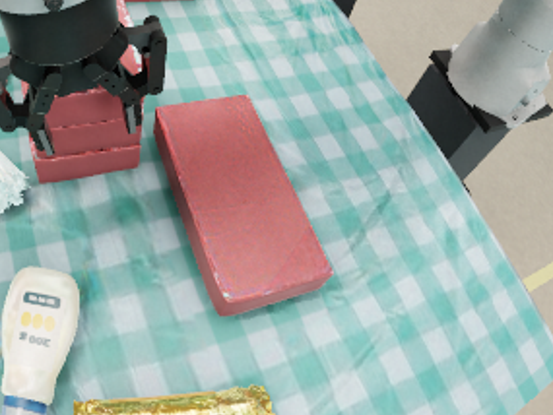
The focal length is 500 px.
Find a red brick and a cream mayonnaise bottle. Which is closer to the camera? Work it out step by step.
Red brick: at (259, 227), depth ≈ 48.2 cm
Cream mayonnaise bottle: at (39, 322), depth ≈ 37.5 cm
Compare the depths: 37.5 < 48.2
Closer to the camera: cream mayonnaise bottle
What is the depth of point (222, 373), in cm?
43.4
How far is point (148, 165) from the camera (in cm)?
54.2
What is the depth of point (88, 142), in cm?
47.0
